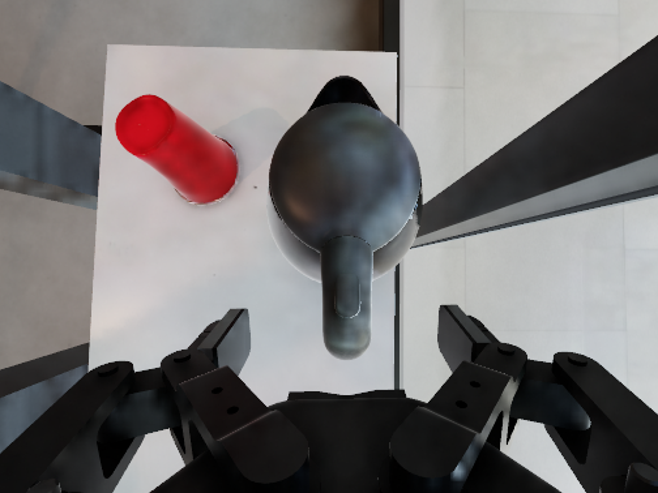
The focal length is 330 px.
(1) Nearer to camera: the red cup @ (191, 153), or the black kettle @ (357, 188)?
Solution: the black kettle
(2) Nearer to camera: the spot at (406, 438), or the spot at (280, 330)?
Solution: the spot at (406, 438)
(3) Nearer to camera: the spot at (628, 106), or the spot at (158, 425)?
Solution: the spot at (158, 425)
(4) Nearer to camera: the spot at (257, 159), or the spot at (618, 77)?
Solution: the spot at (618, 77)
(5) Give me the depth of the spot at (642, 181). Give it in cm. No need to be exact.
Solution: 17 cm
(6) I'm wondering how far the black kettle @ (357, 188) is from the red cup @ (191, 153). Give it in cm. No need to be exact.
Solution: 22 cm
